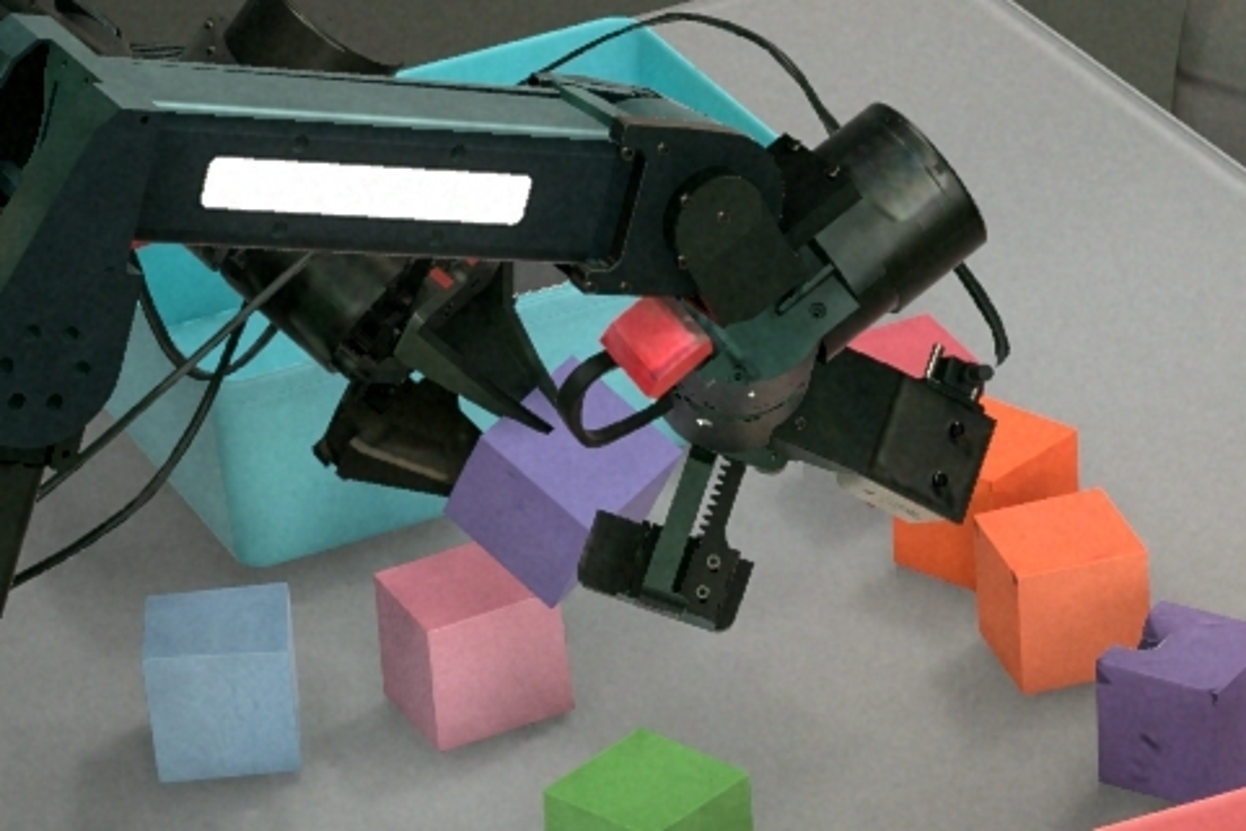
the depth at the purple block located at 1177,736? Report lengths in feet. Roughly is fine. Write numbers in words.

Eight feet

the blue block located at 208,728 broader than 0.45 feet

No

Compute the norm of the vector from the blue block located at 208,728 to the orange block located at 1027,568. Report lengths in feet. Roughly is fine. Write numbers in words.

One foot

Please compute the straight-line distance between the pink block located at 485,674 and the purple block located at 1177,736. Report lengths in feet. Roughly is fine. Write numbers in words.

One foot

